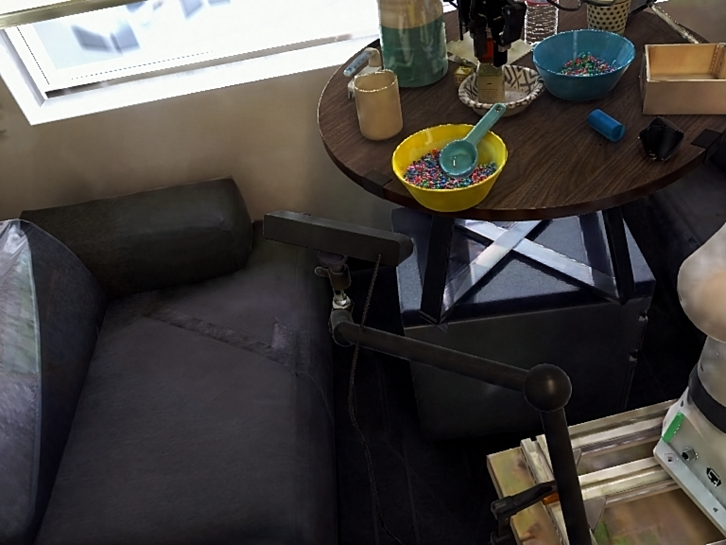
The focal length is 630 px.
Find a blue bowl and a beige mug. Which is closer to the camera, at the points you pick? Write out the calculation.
Blue bowl: at (567, 43), depth ≈ 119.3 cm
Beige mug: at (381, 94), depth ≈ 107.5 cm
Depths: 107.5 < 119.3
Answer: beige mug
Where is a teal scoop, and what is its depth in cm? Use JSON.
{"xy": [465, 167], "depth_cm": 101.5}
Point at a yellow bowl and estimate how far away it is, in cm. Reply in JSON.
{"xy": [430, 138], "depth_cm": 103.1}
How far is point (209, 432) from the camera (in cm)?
154.7
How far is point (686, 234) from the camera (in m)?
1.81
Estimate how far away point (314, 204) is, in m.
2.17
